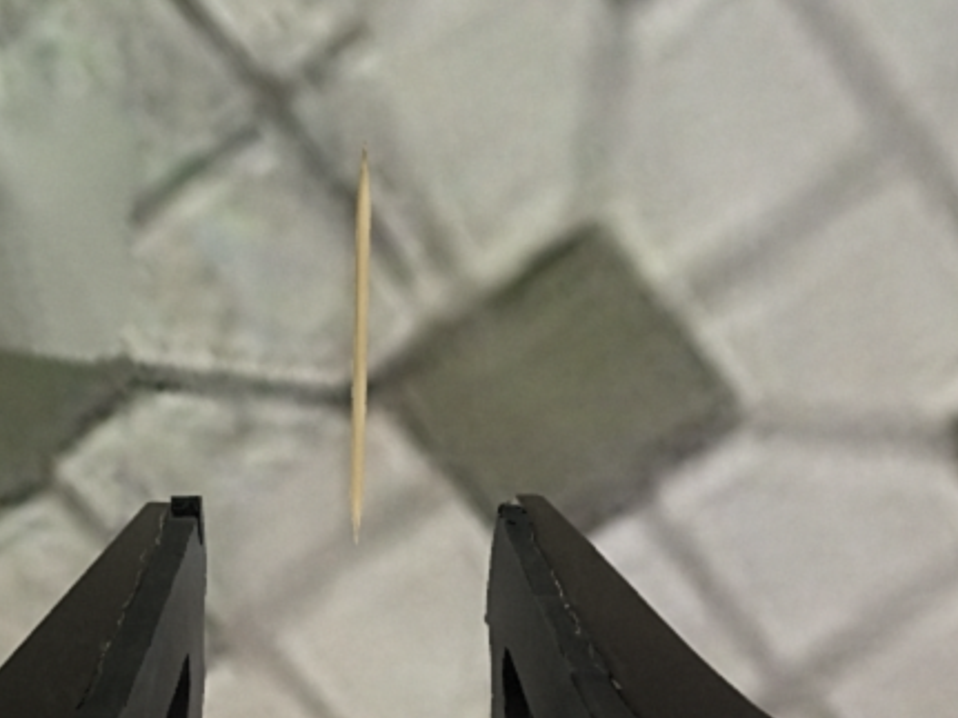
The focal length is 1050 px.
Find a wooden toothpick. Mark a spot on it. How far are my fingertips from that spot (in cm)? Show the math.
Where the fingertips would meet: pixel (346, 550), depth: about 10.0 cm
Wooden toothpick: pixel (361, 256), depth: about 15.1 cm
Ahead = object depth - fingertip depth = 15.1 - 10.0 = 5.1 cm
Right of the fingertips: about 0.3 cm
Down from the fingertips: about -2.9 cm
Distance = sqrt(ahead^2 + right^2 + down^2) = sqrt(5.1^2 + 0.3^2 + (-2.9)^2) = 5.9 cm
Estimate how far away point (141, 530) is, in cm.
9.1
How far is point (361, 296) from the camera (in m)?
0.15
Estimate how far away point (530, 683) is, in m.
0.08
